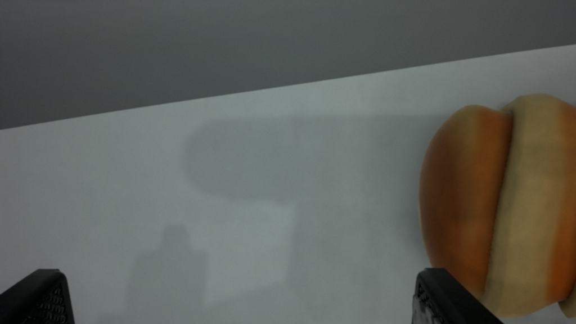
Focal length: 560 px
Compare the depth of the point at (422, 292) and the point at (575, 248). Which is farther?
=> The point at (575, 248)
What distance separates the point at (471, 192) from the camera?
=> 147 millimetres
Of the two, the point at (57, 282) and the point at (440, 250), which one is farther back?
=> The point at (440, 250)
